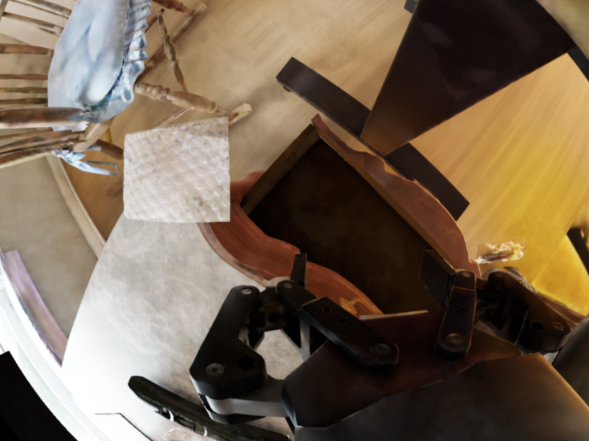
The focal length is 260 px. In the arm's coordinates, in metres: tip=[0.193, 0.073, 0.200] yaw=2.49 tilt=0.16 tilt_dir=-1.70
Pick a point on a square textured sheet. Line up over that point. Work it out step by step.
Square textured sheet: at (191, 180)
Going straight down, the gripper lands at: (347, 213)
Error right in the image ≈ -0.135 m
Error up in the image ≈ 0.057 m
Image right, in the arm's axes = (cos(yaw), sin(yaw)) = (cos(2.49), sin(2.49)) = (-0.795, 0.606)
Image up, in the arm's axes = (-sin(yaw), cos(yaw)) = (-0.606, -0.795)
Move = error right × image right + error up × image up = -0.135 × (-0.795, 0.606) + 0.057 × (-0.606, -0.795) = (0.073, -0.127) m
Target = tip + move = (0.193, 0.073) + (0.073, -0.127) = (0.266, -0.054) m
Distance to move = √(0.073² + (-0.127)²) = 0.146 m
Already lined up (within 0.02 m)? 0.146 ≥ 0.02, so no
